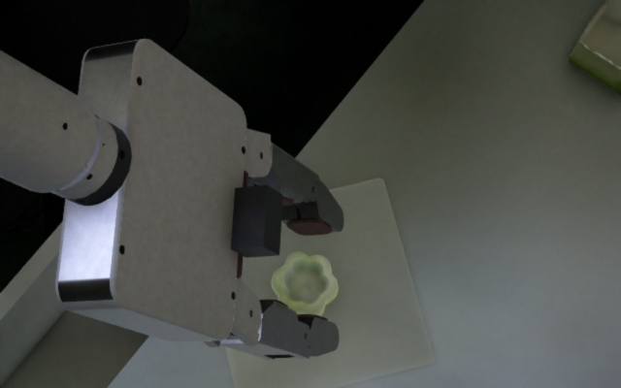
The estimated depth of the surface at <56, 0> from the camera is 115.7 cm.
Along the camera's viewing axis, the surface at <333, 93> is 139.8 cm out.
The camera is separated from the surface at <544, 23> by 94.6 cm.
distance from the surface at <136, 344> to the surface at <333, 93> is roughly 50.3 cm
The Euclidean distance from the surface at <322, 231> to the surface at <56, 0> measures 49.9 cm.
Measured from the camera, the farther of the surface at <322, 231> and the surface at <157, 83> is the surface at <322, 231>.
